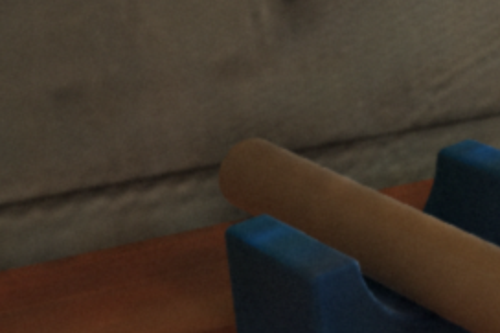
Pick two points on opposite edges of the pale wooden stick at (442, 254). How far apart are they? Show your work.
Actual size: about 1.5 cm
Opposite edges: (420, 305), (455, 227)
Size in pixels = sqrt((455 - 420)^2 + (305 - 227)^2) = 85 px
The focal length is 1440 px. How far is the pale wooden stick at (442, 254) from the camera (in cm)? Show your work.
Distance from the camera = focal length * actual size / size in pixels = 1440 * 1.5 / 85 = 25.4 cm
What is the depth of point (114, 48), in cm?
31.4
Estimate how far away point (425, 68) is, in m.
0.343
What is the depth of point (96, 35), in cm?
31.2
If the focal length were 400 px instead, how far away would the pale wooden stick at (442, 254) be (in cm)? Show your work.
Distance from the camera = focal length * actual size / size in pixels = 400 * 1.5 / 85 = 7.1 cm
